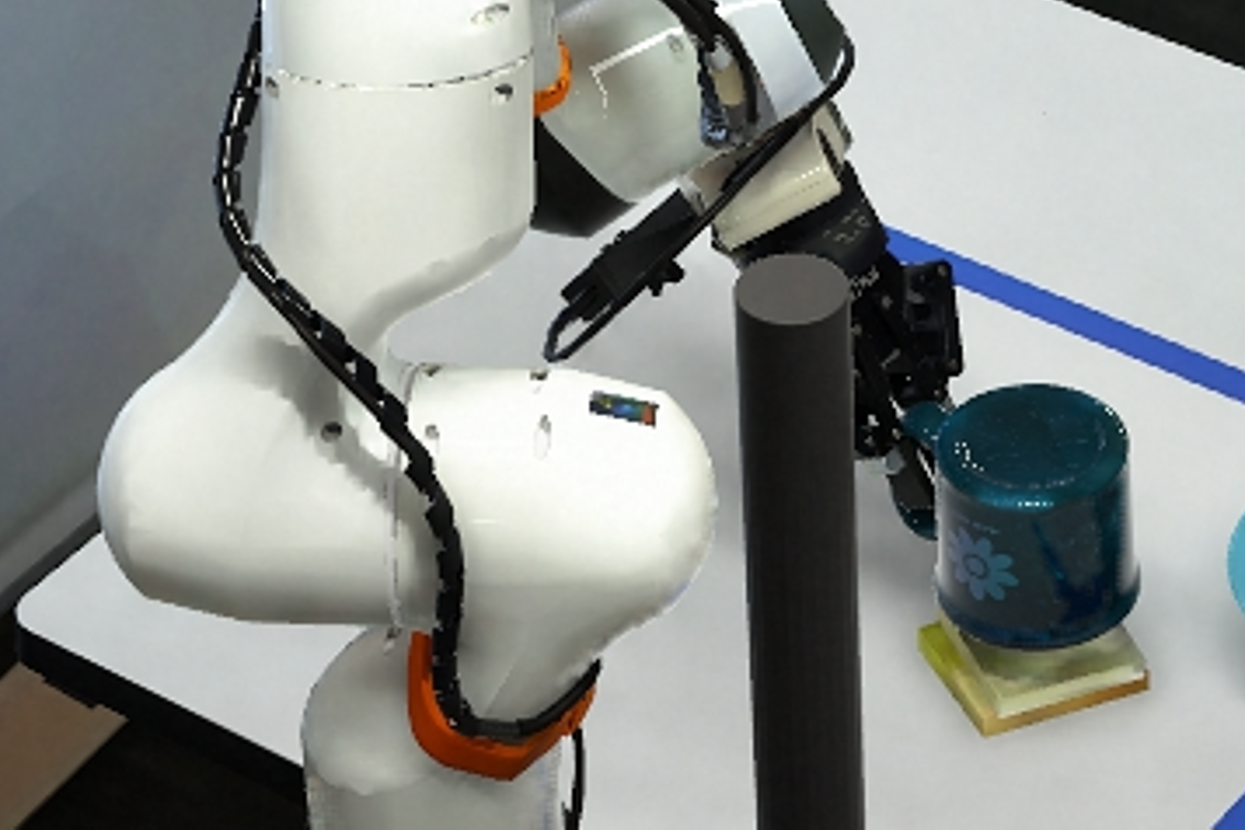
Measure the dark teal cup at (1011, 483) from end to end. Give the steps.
Actual size ≈ 13.1 cm
Edge pixels: (1003, 387), (1025, 652)
Size in the image = √((1025 - 1003)² + (652 - 387)²) = 266 px
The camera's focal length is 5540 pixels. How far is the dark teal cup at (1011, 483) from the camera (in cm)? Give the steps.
Distance from the camera = focal length · actual size / size in the image = 5540 · 13.1 / 266 = 272.8 cm
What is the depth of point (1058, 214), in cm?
311.4
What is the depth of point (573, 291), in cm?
276.4
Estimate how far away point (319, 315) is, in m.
2.204
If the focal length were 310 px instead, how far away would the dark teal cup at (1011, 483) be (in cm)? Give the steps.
Distance from the camera = focal length · actual size / size in the image = 310 · 13.1 / 266 = 15.3 cm
